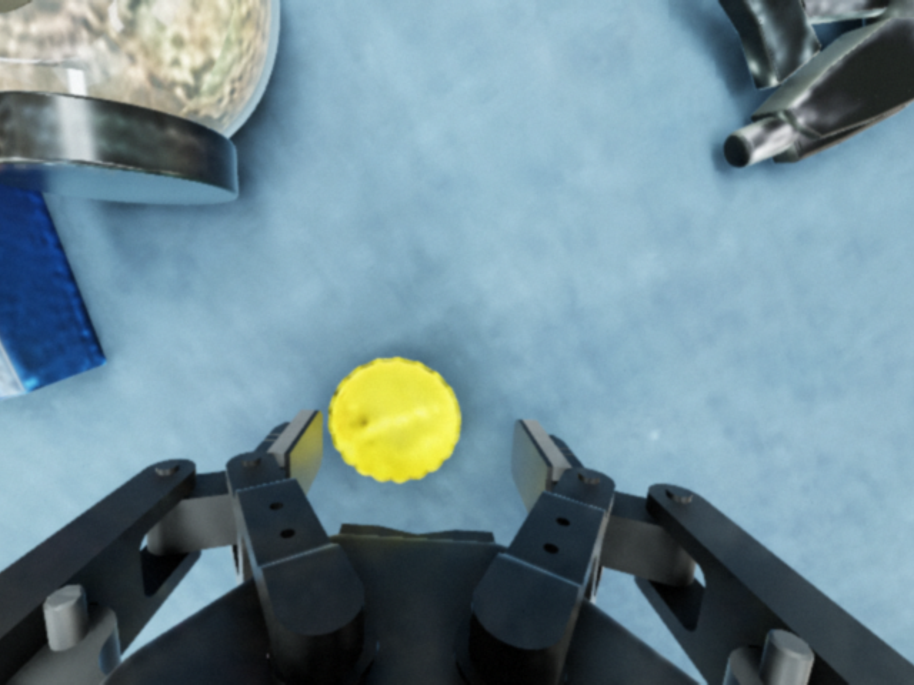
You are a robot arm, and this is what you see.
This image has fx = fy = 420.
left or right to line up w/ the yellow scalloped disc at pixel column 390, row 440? left
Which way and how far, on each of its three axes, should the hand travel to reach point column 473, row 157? right: 0.020 meters; up: 0.100 meters; forward: 0.020 meters
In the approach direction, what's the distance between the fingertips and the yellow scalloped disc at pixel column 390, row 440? 0.017 meters
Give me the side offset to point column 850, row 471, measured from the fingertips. right: 0.178 meters
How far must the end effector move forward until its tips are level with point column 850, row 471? 0.024 meters
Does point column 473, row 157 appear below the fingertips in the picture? no
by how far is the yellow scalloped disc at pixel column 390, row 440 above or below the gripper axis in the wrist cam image down: 0.008 meters
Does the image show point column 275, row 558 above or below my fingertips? below
